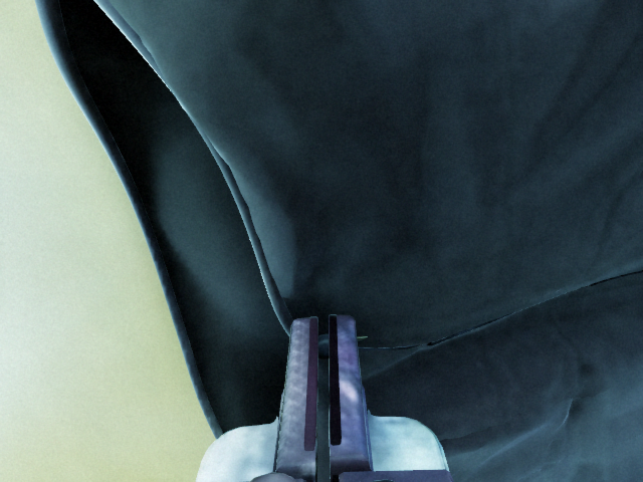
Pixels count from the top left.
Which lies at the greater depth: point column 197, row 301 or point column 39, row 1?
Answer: Point column 197, row 301.
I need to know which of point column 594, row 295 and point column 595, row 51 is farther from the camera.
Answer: Point column 594, row 295.
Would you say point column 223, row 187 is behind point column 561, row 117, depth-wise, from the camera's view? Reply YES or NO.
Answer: YES.
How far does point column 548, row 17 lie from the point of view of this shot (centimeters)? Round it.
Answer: Around 6 cm.
